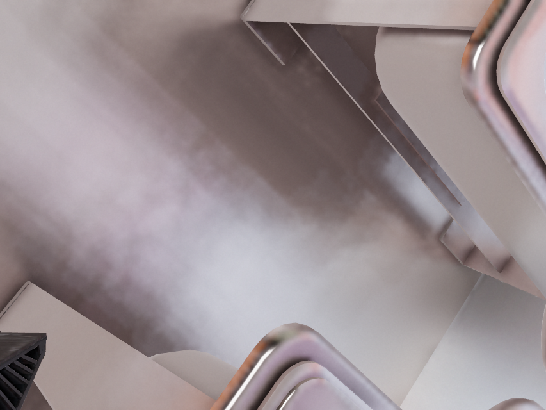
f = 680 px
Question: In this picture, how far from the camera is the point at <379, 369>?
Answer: 52.9 centimeters

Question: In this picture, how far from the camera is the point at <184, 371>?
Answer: 24.6 centimeters

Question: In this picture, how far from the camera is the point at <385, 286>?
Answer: 51.4 centimeters

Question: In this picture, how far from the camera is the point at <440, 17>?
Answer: 26.5 centimeters

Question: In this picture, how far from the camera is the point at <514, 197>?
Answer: 32.2 centimeters

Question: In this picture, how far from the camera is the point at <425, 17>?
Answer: 27.1 centimeters

